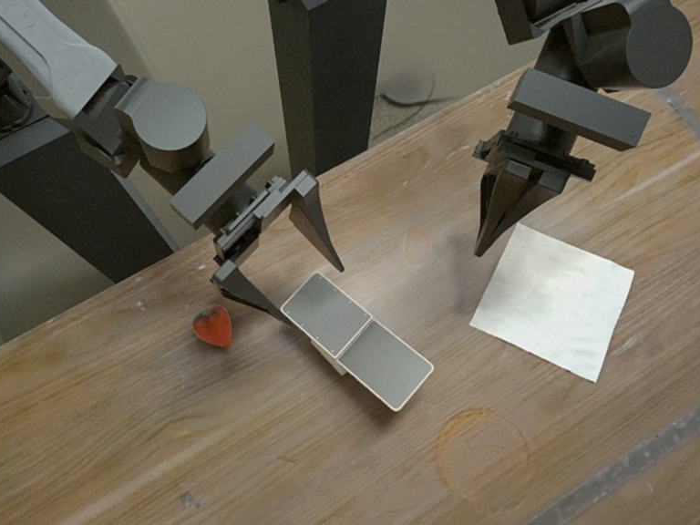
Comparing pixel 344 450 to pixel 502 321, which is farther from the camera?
pixel 502 321

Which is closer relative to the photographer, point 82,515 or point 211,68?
point 82,515

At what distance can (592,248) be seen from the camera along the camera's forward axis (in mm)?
718

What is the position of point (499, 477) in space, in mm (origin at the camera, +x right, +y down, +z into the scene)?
(159, 230, 632)

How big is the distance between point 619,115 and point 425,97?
4.705ft

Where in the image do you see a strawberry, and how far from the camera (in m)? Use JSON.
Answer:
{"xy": [206, 322], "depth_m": 0.630}

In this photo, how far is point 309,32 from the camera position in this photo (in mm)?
861

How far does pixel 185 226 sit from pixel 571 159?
4.381 feet

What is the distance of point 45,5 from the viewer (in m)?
1.86

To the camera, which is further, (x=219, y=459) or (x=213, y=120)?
(x=213, y=120)

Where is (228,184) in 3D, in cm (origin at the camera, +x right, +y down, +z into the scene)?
(-9.3, -5.9, 43.3)

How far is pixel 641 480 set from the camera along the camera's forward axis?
63.8cm

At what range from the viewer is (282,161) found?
1710 mm

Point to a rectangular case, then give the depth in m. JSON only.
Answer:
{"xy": [367, 360], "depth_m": 0.600}

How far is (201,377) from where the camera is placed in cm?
65.2

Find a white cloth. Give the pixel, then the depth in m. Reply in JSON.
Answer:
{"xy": [560, 279], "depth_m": 0.702}

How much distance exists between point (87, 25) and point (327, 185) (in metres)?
1.54

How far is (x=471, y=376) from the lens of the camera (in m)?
0.67

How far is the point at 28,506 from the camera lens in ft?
1.97

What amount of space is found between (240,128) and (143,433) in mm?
1265
